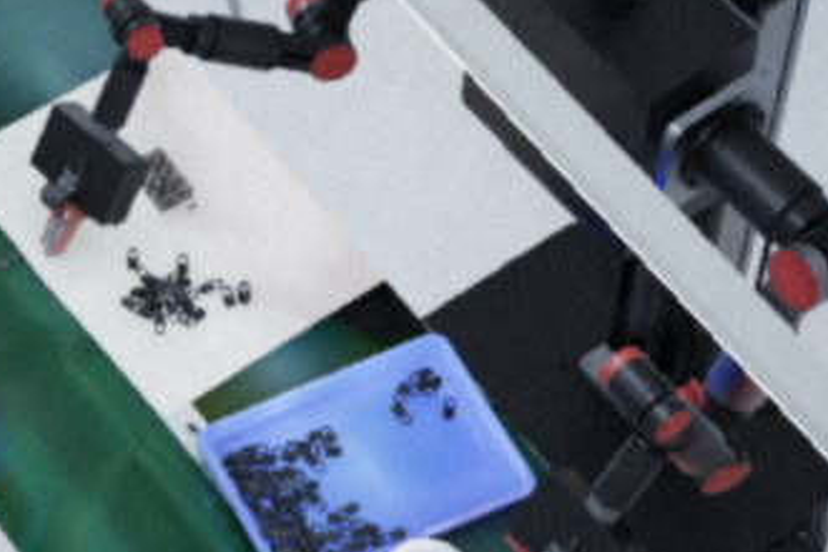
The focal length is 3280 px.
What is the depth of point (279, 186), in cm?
413.6
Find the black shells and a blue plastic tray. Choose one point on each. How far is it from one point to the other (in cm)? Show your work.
Black shells: pixel (332, 538), depth ≈ 384.9 cm
Blue plastic tray: pixel (432, 495), depth ≈ 387.7 cm
Difference across the image ≈ 13.1 cm
Depth difference = 387.7 - 384.9 = 2.8 cm
Straight-line distance = √(difference across the image² + depth difference²) = √(13.1² + 2.8²) = 13.4 cm
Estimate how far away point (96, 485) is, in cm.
391.5
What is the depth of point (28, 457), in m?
3.941
